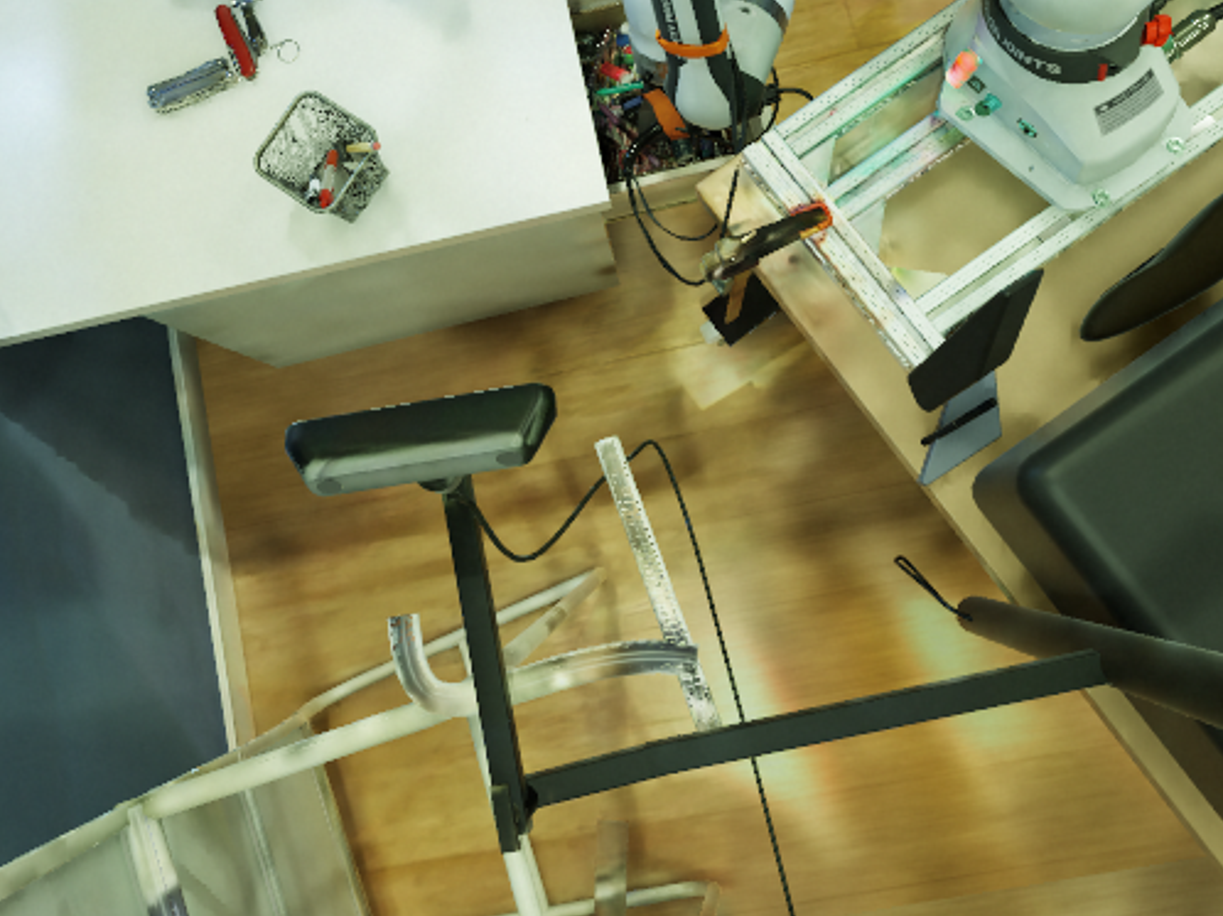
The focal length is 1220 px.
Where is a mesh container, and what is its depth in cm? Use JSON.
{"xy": [374, 182], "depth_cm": 126.5}
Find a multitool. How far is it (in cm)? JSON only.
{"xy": [200, 79], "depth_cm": 130.1}
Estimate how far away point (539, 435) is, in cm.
73.3
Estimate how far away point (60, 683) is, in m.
1.417
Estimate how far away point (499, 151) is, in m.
1.253
